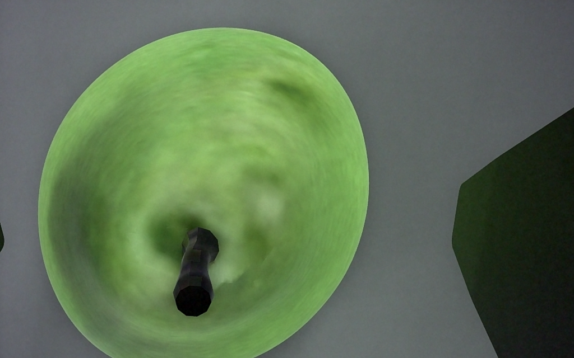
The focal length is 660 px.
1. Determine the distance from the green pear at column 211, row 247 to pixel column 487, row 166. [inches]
approximately 1.5 inches
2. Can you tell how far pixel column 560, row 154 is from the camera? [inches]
approximately 2.7 inches
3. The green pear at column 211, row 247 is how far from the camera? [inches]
approximately 3.3 inches
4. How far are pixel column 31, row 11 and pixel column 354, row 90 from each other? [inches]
approximately 3.6 inches
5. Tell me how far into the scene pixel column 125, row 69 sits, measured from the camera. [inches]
approximately 5.0 inches
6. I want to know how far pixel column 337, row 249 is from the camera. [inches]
approximately 4.6 inches
